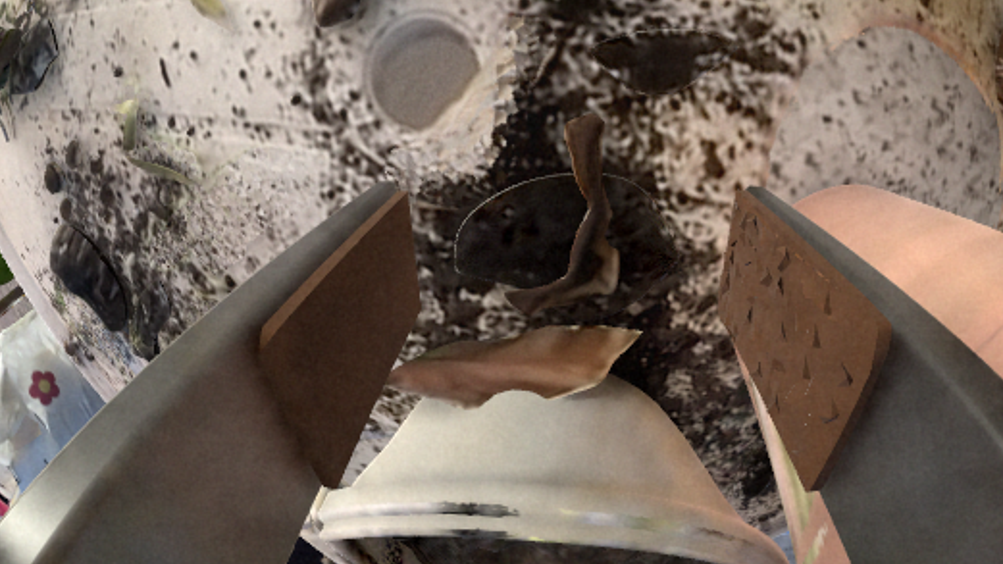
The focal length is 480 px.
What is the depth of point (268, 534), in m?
0.04
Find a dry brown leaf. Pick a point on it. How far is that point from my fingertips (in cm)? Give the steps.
Where the fingertips would meet: pixel (571, 251), depth ≈ 8.9 cm
Dry brown leaf: pixel (588, 357), depth ≈ 18.6 cm
Forward = object depth - fingertip depth = 18.6 - 8.9 = 9.7 cm
Right of the fingertips ≈ 1.2 cm
Down from the fingertips ≈ 3.9 cm
Straight-line distance = √(forward² + right² + down²) = √(9.7² + 1.2² + 3.9²) = 10.5 cm
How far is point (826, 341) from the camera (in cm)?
5.0
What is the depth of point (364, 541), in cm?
11.9
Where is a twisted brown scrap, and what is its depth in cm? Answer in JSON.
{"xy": [590, 243], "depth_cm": 17.9}
